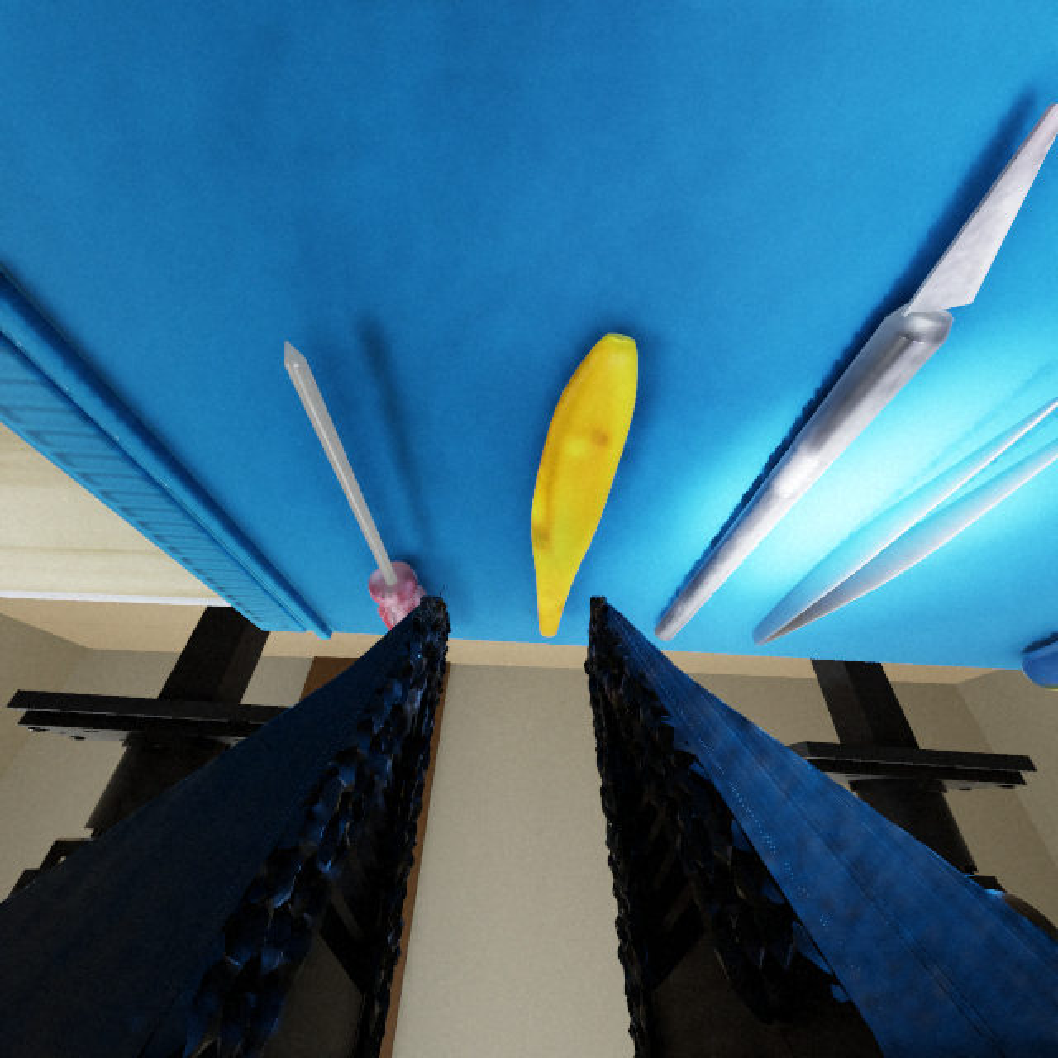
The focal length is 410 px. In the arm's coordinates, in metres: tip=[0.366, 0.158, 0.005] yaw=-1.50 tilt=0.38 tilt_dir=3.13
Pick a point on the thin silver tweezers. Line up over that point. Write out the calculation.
Thin silver tweezers: pixel (853, 554)
Going straight down, the gripper lands at: (521, 539)
Error right in the image ≈ 0.085 m
Error up in the image ≈ 0.010 m (measured parallel to the ground, though from here the point appears below the landing spot)
Image right, in the arm's axes = (cos(yaw), sin(yaw)) = (cos(-1.50), sin(-1.50)) = (0.071, -0.997)
Image up, in the arm's axes = (-sin(yaw), cos(yaw)) = (0.997, 0.071)
Move = error right · image right + error up · image up = 0.085 · (0.071, -0.997) + 0.010 · (0.997, 0.071) = (0.016, -0.084) m
Target = tip + move = (0.366, 0.158) + (0.016, -0.084) = (0.382, 0.074) m
Distance to move = √(0.016² + (-0.084)²) = 0.086 m
Lined up to begin with (within 0.02 m)? 0.086 ≥ 0.02, so no
